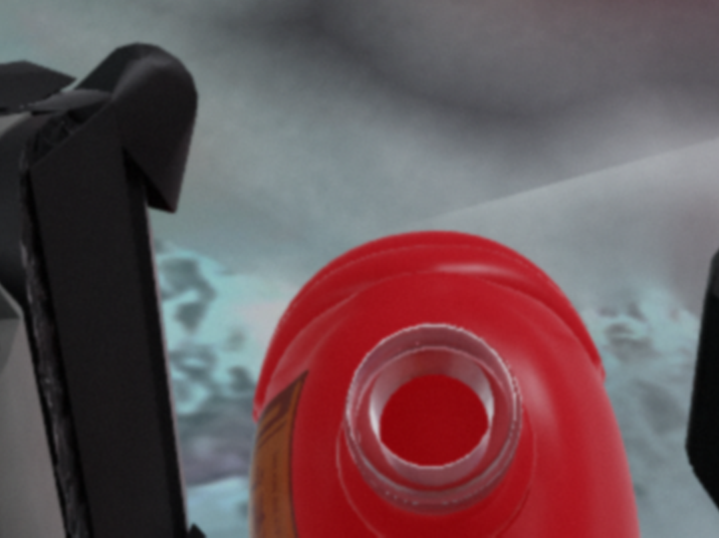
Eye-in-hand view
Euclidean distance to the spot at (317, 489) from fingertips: 53 millimeters
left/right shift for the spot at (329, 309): Left by 24 millimeters
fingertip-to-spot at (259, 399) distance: 92 millimeters
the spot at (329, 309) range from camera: 175 millimeters
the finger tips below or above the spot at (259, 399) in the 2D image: Above
